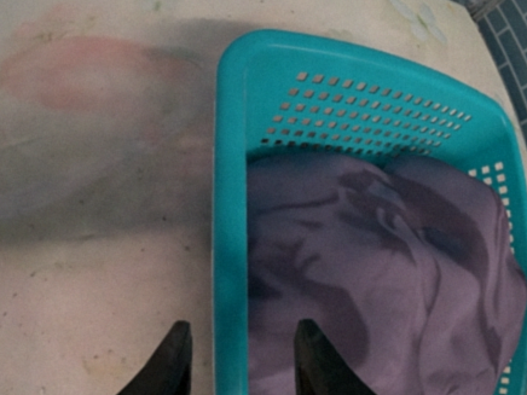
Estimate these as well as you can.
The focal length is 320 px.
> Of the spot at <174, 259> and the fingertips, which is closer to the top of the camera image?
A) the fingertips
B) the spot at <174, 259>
B
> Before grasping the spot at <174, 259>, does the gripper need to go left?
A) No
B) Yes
B
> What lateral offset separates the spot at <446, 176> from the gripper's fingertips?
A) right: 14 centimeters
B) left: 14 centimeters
A
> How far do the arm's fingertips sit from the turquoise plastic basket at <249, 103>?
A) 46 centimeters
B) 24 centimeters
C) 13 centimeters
C
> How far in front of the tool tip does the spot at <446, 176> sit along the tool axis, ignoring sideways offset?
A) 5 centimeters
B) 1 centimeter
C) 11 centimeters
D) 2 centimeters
C
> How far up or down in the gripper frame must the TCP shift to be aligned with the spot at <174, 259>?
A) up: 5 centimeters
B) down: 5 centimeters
B
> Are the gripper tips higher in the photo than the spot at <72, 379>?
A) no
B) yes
B
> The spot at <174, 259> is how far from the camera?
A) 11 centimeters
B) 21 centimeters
B
